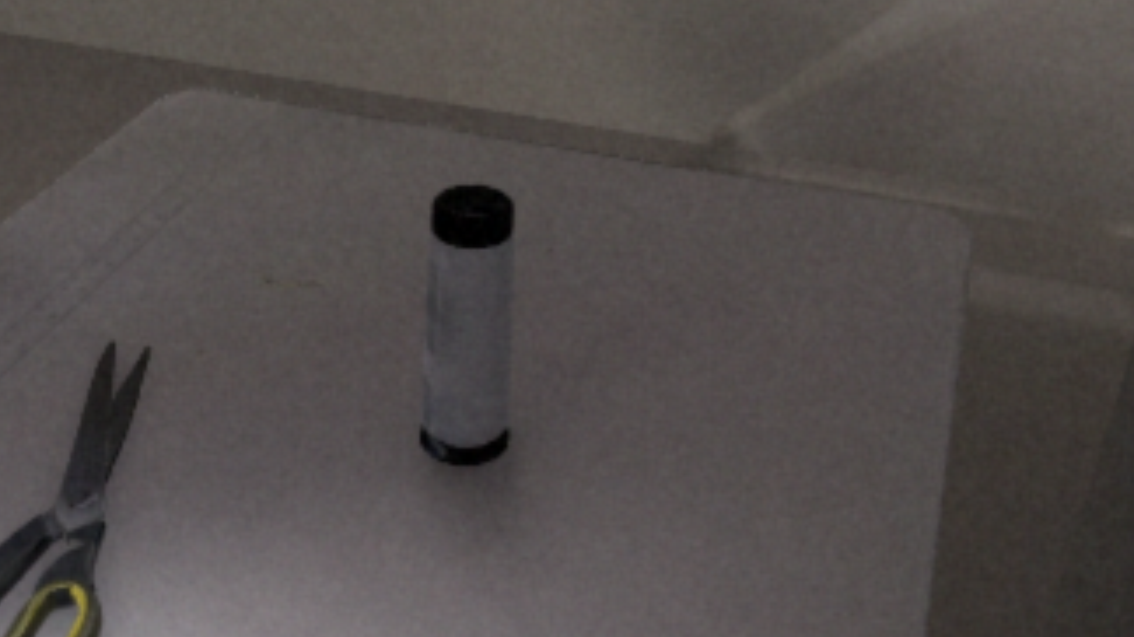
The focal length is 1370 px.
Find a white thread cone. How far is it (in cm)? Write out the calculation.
Position in the image: (453, 414)
Edges: (464, 465), (471, 185)
Size in pixels = sqrt((471 - 464)**2 + (465 - 185)**2) = 280 px
True size ~ 13.4 cm
Distance = focal length * true size / size in pixels = 1370 * 13.4 / 280 = 65.6 cm
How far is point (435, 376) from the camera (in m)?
0.62
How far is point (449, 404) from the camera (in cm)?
62.5
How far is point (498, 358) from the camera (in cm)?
61.8
